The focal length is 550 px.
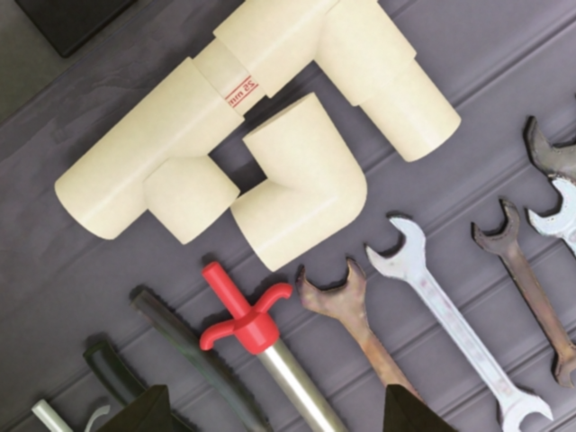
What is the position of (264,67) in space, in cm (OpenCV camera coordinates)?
(-1.0, -6.2, 22.9)

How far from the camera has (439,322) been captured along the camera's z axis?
0.961ft

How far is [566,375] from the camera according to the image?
30.4cm

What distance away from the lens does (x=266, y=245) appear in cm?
24.4

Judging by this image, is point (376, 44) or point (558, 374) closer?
point (376, 44)

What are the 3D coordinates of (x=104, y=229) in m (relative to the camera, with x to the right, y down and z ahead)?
(-0.081, 0.006, 0.244)

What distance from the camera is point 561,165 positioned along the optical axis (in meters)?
0.279

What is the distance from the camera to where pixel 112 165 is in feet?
0.768

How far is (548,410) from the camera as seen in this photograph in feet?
1.012

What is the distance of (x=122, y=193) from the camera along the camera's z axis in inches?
9.34

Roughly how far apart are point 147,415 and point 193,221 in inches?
6.01

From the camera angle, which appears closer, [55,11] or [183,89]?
[183,89]

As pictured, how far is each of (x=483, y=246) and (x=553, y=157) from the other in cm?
5.5

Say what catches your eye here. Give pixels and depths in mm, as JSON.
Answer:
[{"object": "cream pipe assembly", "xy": [349, 37], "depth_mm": 229}, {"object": "medium rusty brown spanner", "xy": [326, 302], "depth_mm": 286}, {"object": "cream elbow fitting", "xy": [336, 187], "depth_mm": 241}, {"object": "medium silver spanner", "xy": [524, 401], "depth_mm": 306}, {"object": "dark handled pliers", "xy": [168, 330], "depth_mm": 279}, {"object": "small silver spanner", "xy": [553, 226], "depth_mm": 285}]

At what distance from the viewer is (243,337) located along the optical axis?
10.88 inches

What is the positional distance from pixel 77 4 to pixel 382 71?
33.6 cm

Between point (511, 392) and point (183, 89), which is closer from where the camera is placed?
point (183, 89)

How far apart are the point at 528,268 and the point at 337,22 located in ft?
0.530
